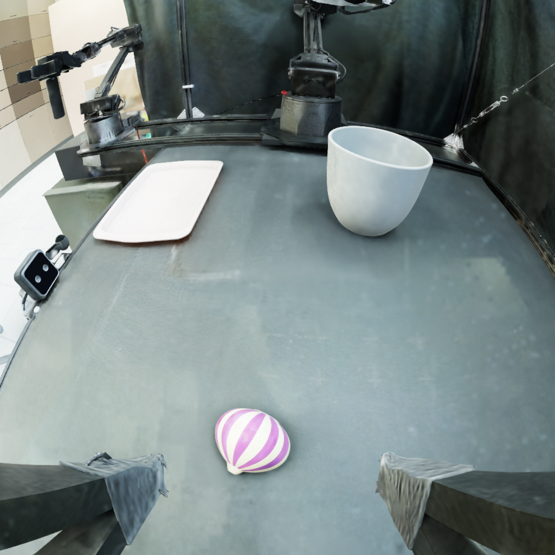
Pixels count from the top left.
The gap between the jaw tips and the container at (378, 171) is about 262 mm.
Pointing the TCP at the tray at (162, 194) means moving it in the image up.
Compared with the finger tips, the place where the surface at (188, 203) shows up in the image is higher.
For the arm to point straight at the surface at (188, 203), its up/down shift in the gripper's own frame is 170 mm up.
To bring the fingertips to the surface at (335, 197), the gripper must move 69 mm right, 156 mm up and 239 mm forward.
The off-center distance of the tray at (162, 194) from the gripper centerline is 176 mm left.
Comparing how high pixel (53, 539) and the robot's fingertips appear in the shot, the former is lower.
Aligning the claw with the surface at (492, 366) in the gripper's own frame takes 216 mm right and 27 mm down.
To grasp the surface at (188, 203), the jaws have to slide left.
